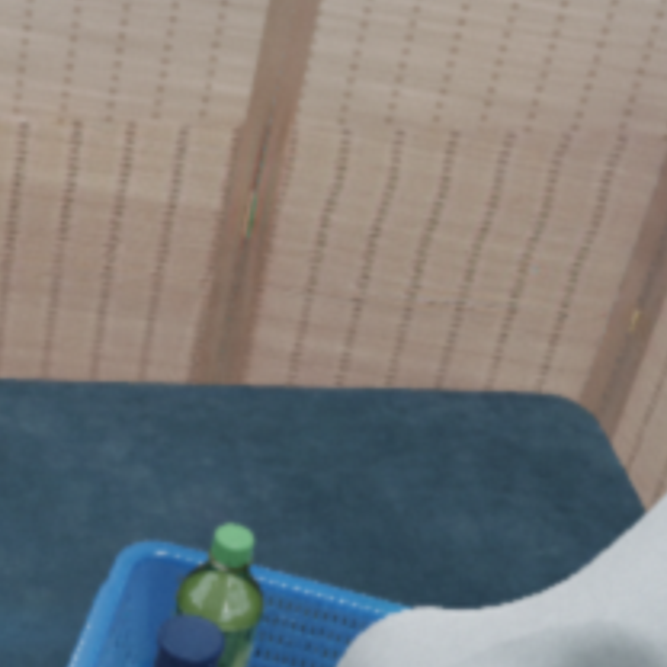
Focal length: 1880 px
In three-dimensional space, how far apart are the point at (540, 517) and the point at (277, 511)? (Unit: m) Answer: 0.26
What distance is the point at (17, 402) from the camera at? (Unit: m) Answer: 1.82
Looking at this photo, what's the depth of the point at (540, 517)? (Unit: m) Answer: 1.83
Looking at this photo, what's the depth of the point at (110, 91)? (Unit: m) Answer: 2.27
